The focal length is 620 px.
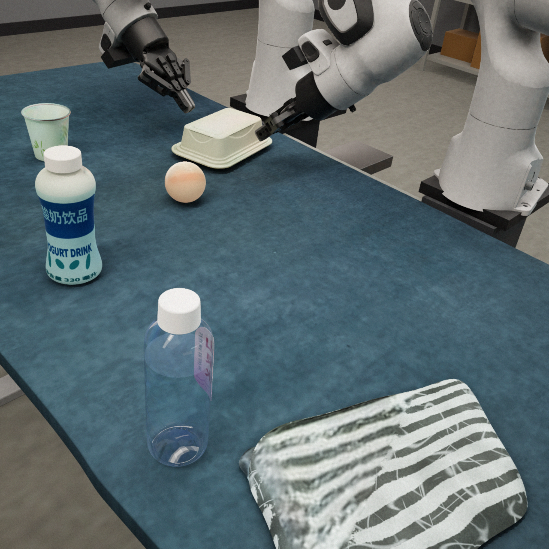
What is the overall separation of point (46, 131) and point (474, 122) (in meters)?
0.698

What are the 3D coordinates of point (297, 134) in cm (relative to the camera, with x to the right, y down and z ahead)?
(5.1, -30.4, 134.3)

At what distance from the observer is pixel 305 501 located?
53.6 cm

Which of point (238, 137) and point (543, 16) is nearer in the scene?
point (543, 16)

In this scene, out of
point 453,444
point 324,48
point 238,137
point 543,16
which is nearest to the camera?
point 453,444

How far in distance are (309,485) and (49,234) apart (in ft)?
1.415

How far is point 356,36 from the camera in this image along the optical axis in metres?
0.895

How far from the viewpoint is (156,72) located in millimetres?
1124

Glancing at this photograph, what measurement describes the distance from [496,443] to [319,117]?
599mm

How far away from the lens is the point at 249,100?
4.342 feet

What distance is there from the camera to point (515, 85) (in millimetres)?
930

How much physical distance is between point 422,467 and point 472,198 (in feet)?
1.906

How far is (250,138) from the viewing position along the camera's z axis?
3.754ft

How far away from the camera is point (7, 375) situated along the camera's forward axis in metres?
1.616

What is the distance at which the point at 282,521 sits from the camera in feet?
1.706

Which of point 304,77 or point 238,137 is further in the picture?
point 238,137

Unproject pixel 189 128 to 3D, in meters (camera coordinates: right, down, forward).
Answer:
(-0.150, -0.256, 1.088)
